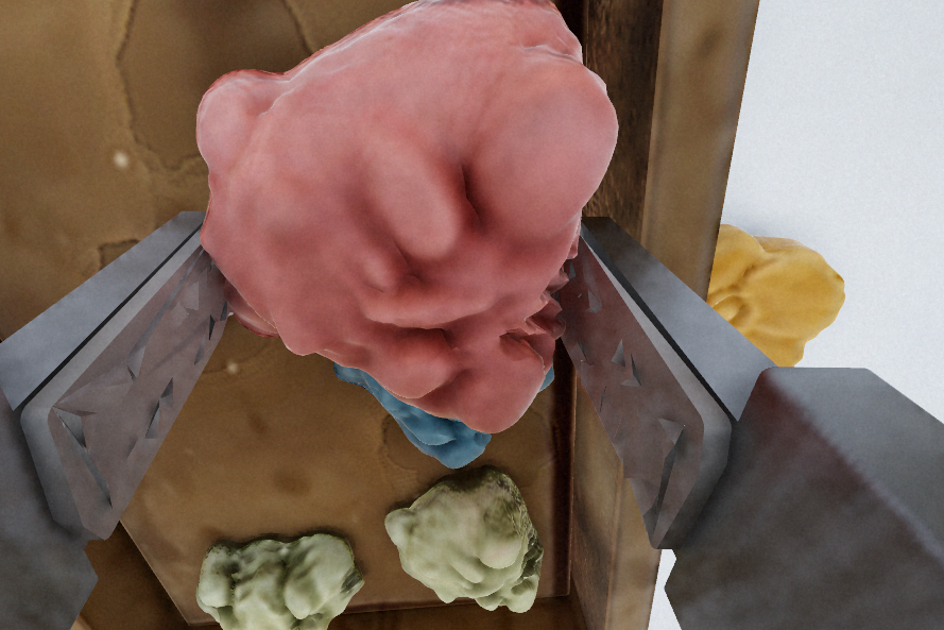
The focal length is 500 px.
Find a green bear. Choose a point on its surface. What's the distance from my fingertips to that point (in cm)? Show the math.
Where the fingertips would meet: at (395, 267), depth ≈ 7.3 cm
Green bear: at (257, 590), depth ≈ 15.6 cm
Ahead = object depth − fingertip depth = 15.6 − 7.3 = 8.3 cm
Right of the fingertips ≈ -4.6 cm
Down from the fingertips ≈ 9.8 cm
Straight-line distance = √(ahead² + right² + down²) = √(8.3² + (-4.6)² + 9.8²) = 13.6 cm
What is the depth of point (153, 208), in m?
0.11
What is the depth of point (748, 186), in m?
0.14
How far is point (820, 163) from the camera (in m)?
0.14
